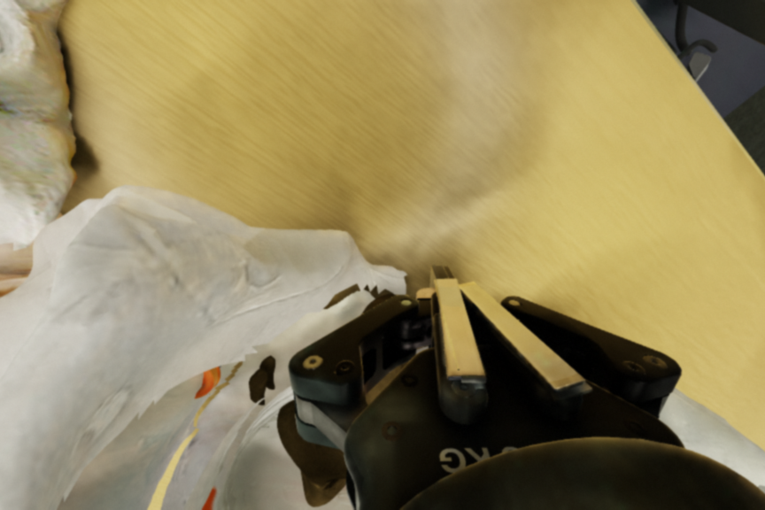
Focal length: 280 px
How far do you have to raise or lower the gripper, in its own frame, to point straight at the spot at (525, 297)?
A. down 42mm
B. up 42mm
A
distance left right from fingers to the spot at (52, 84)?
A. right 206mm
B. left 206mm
B
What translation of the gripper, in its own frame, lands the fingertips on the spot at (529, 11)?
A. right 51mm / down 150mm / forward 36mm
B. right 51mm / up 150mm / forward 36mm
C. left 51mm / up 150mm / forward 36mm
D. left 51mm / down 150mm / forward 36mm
B
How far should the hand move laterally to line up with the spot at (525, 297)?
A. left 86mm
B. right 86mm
B
